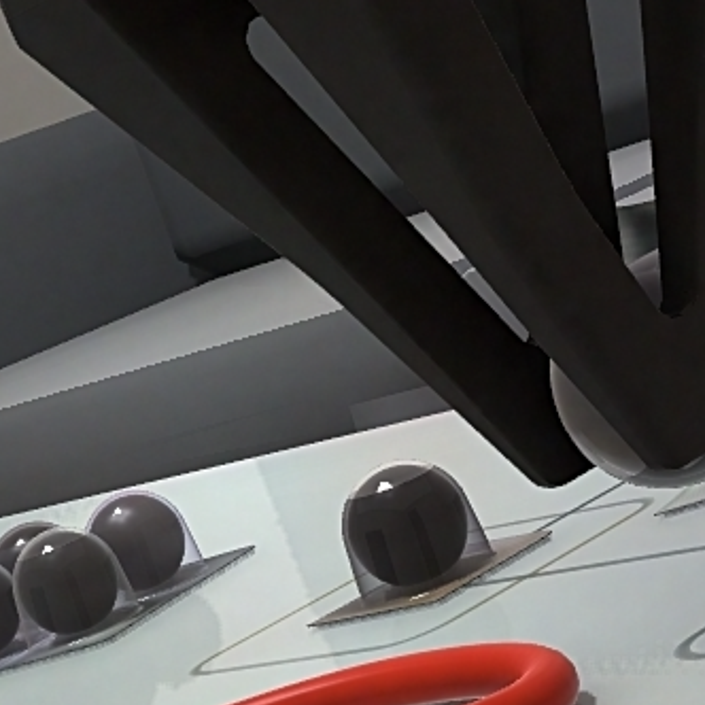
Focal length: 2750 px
In camera coordinates, the red handled scissors at [536, 691] has a depth of 14.4 in.
In camera coordinates, the spot at pixel [661, 113] has a depth of 11.1 in.
In camera coordinates, the spot at pixel [559, 149] has a depth of 11.9 in.
In camera coordinates, the spot at pixel [345, 695] has a depth of 16.2 in.
In camera coordinates, the spot at pixel [119, 349] has a depth of 80.3 in.
In camera coordinates, the spot at pixel [294, 187] has a depth of 11.3 in.
